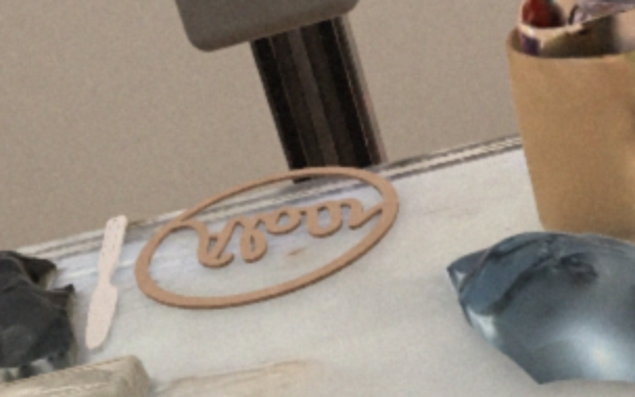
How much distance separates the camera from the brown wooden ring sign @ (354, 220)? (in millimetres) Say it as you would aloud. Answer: Six hundred thirty-three millimetres
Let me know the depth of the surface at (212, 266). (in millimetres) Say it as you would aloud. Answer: Six hundred thirty-one millimetres
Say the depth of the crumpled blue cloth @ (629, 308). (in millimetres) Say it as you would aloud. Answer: Four hundred thirty-five millimetres
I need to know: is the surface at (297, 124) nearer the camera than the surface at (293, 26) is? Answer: No
